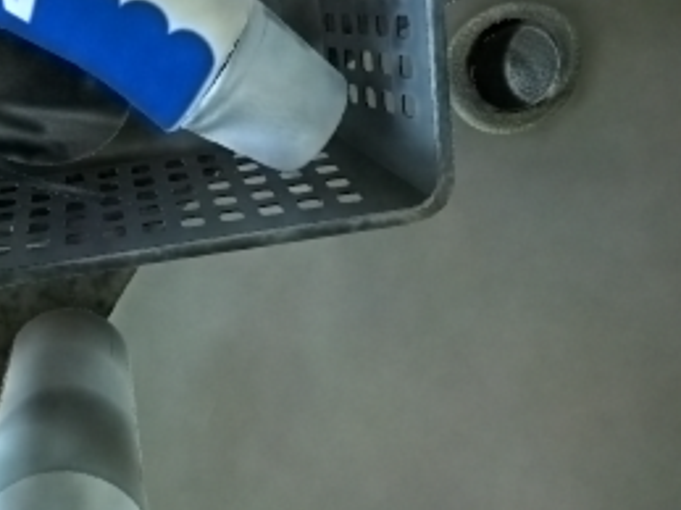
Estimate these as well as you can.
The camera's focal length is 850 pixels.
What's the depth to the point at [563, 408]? Around 44.6 cm
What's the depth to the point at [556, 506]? Around 44.2 cm
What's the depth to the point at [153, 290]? Around 32.7 cm
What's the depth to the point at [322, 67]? Around 18.1 cm
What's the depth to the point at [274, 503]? Around 37.7 cm
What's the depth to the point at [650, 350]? Around 45.1 cm
